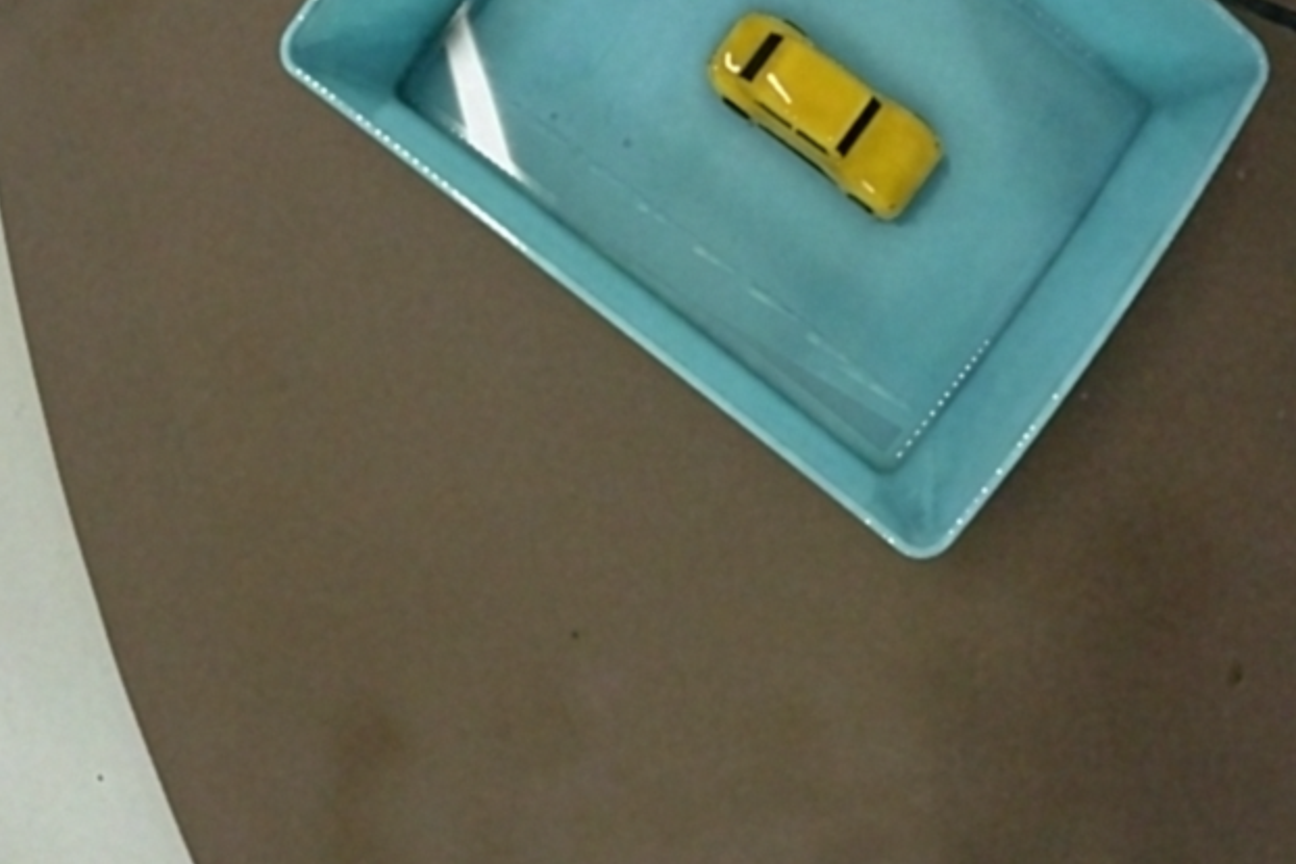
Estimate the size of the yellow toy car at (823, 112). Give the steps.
Real size ≈ 10.5 cm
Endpoints: (725, 39), (920, 185)
Size in the image = √((920 - 725)² + (185 - 39)²) = 244 px
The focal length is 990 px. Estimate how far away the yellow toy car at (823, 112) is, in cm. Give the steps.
Depth = focal length × real size / size in the image = 990 × 10.5 / 244 = 42.6 cm
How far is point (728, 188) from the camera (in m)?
0.435
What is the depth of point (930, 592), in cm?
41.7
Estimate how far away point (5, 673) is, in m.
0.552
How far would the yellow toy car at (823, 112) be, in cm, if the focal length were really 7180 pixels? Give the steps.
Depth = focal length × real size / size in the image = 7180 × 10.5 / 244 = 309.0 cm
